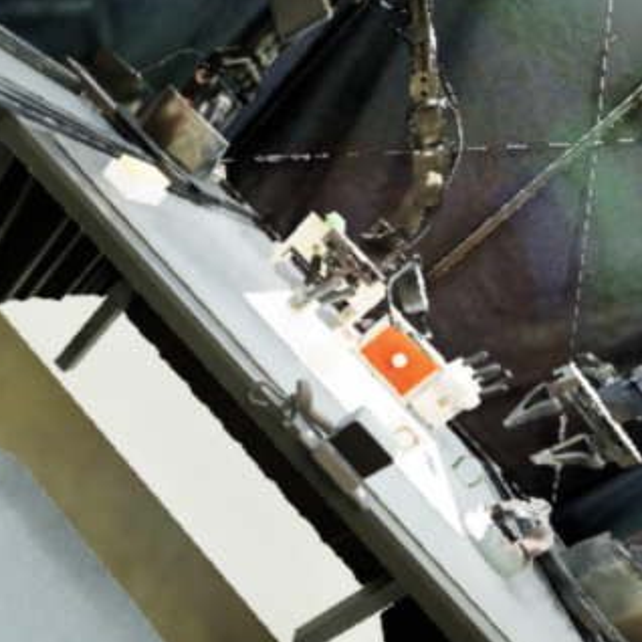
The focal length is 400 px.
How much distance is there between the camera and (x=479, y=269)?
3.387 feet

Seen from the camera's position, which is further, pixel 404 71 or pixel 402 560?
pixel 404 71

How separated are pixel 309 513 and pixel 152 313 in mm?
766

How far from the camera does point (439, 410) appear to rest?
2.658ft

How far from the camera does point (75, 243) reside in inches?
34.15

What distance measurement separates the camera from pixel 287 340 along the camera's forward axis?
46.1cm

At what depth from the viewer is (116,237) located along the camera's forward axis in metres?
0.323

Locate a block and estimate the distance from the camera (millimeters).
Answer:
(114, 176), 388 millimeters

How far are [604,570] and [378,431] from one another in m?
0.507

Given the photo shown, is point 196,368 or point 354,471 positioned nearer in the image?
point 354,471

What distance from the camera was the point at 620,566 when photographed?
0.592 m

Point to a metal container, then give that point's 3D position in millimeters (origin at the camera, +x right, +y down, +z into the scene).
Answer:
[495,540], at (182, 241, 462)

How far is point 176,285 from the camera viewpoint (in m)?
0.334

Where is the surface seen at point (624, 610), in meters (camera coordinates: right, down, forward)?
(0.378, 0.375, 0.569)

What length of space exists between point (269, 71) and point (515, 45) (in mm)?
542

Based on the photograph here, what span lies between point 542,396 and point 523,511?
21.1 centimetres

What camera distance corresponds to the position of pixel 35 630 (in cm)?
21.2

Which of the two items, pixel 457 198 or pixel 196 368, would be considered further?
pixel 196 368

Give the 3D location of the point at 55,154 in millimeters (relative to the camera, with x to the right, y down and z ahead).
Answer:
(-244, -151, 330)
